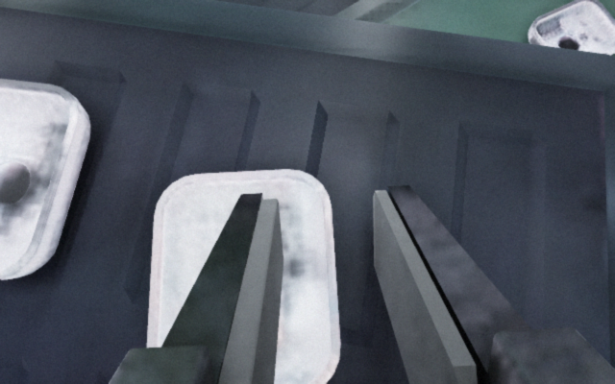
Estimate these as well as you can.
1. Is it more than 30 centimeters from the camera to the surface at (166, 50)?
no
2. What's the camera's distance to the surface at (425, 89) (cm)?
That's 9.7 centimeters.
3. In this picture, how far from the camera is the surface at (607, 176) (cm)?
It's about 9.0 centimeters away.
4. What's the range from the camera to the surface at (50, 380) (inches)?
It's 3.2 inches away.
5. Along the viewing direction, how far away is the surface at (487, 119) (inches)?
Its depth is about 3.7 inches.
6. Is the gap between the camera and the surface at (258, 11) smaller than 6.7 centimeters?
no
